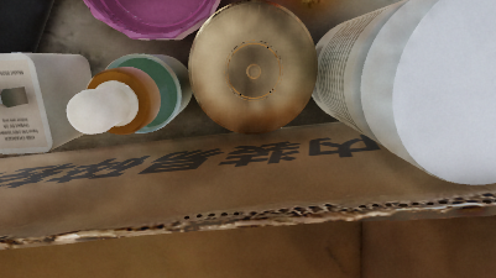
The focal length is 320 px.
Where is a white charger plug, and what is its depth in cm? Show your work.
Position in the image: (38, 80)
Edges: (25, 53), (25, 153)
Apparent size = 153 - 53 = 100 px
Real size ≈ 4.0 cm
Distance from the camera = focal length * real size / apparent size = 320 * 4.0 / 100 = 12.8 cm
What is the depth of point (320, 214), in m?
0.075
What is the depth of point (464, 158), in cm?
7.9
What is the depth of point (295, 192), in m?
0.088
